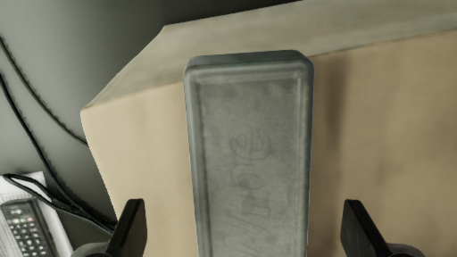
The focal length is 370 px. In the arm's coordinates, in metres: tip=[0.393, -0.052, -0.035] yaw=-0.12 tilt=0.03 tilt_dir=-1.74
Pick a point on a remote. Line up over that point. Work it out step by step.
Remote: pixel (33, 238)
Where the gripper would land: (242, 184)
Error right in the image: about -0.275 m
Error up in the image: about -0.235 m
Image right, in the arm's axes = (cos(yaw), sin(yaw)) = (cos(-0.12), sin(-0.12)) = (0.993, -0.120)
Image up, in the arm's axes = (-sin(yaw), cos(yaw)) = (0.120, 0.993)
Move = error right * image right + error up * image up = -0.275 * (0.993, -0.120) + (-0.235) * (0.120, 0.993) = (-0.301, -0.200) m
New position = tip + move = (0.393, -0.052) + (-0.301, -0.200) = (0.092, -0.252) m
Length of the move = sqrt((-0.301)^2 + (-0.200)^2) = 0.361 m
Lined up before the move (within 0.02 m)? 0.361 >= 0.02, so no
